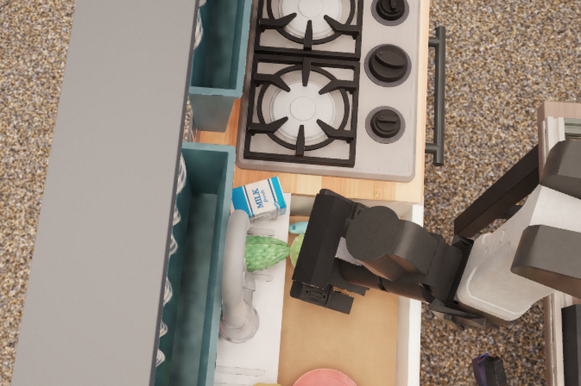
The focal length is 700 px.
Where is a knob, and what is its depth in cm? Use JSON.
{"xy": [382, 59], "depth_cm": 85.1}
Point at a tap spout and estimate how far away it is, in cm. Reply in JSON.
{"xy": [230, 304], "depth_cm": 61.6}
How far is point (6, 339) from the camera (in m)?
1.324
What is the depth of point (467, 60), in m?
1.468
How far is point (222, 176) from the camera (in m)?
0.729
